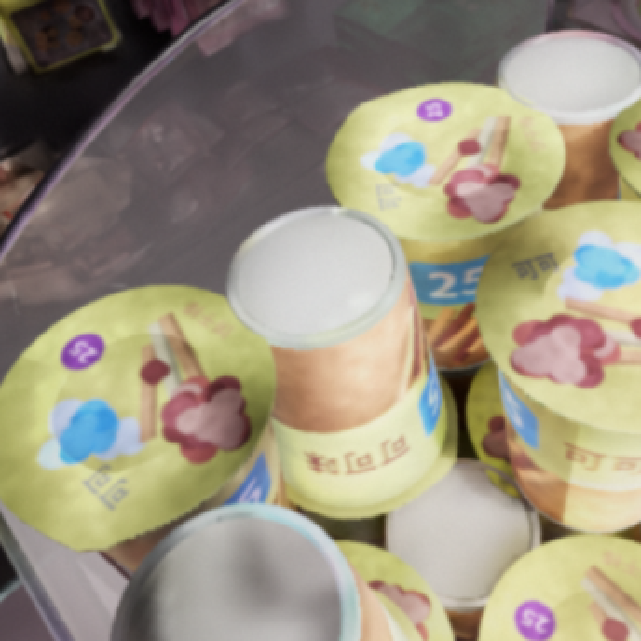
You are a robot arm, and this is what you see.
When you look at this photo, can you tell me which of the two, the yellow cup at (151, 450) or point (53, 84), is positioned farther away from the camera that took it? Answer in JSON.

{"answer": "point (53, 84)"}

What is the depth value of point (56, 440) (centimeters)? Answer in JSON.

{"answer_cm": 17.4}

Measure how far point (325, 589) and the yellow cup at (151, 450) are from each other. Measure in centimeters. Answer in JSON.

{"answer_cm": 5.2}

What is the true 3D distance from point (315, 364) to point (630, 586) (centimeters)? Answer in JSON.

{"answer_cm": 11.4}

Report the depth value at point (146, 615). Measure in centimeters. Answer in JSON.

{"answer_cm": 14.6}

